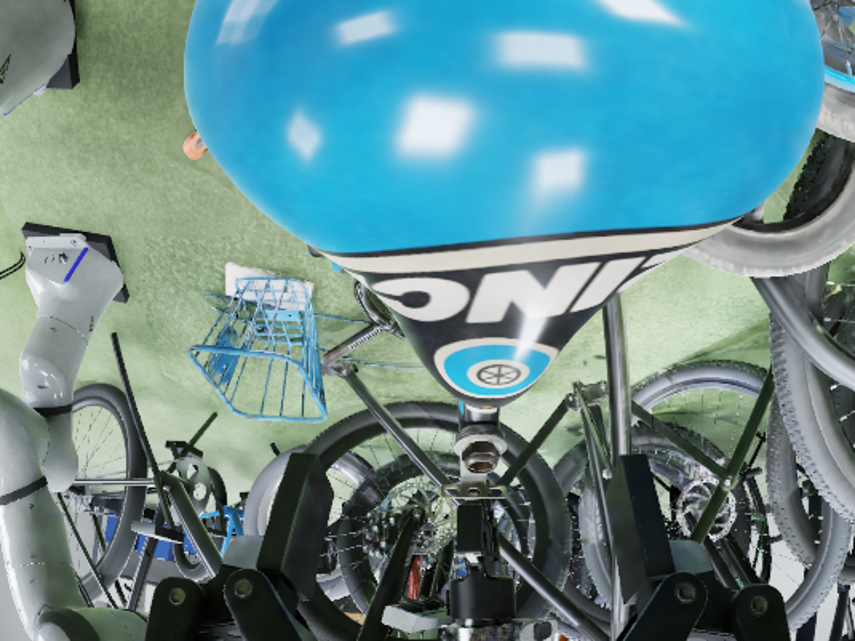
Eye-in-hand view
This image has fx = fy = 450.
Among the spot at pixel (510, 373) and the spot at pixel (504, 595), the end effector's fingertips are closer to the spot at pixel (510, 373).
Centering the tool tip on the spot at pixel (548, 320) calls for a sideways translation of 2.3cm right.
